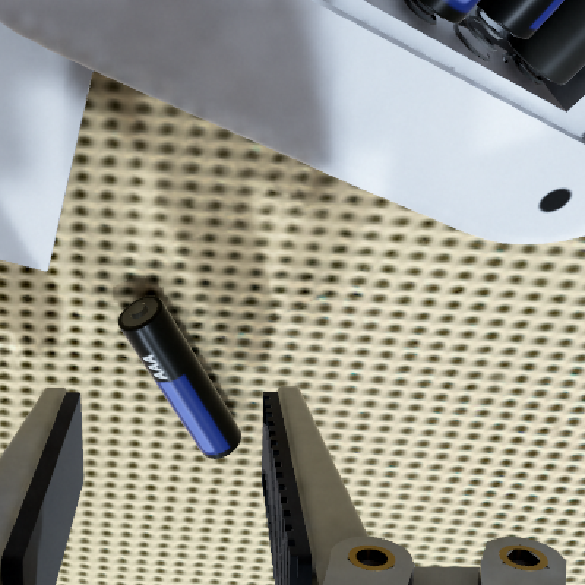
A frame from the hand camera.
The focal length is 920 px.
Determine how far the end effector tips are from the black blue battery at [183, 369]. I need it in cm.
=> Approx. 1.5 centimetres
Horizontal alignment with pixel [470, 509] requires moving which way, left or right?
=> Right
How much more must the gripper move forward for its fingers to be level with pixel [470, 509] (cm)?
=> Approx. 3.7 centimetres
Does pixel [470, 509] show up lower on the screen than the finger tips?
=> Yes
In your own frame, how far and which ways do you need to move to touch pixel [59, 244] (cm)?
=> Left 2.4 centimetres, up 3.8 centimetres, forward 1.1 centimetres
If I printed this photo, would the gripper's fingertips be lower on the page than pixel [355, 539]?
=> No
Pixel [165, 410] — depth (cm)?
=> Approx. 21.9 centimetres
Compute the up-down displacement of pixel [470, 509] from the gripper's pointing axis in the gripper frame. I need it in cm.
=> Down 3.7 centimetres
